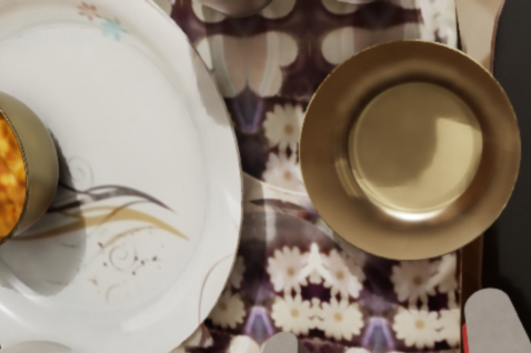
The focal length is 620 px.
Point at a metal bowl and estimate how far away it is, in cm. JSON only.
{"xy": [428, 192], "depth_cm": 38.8}
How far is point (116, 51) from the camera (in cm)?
43.0
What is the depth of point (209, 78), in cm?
38.2
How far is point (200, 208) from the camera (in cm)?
44.0
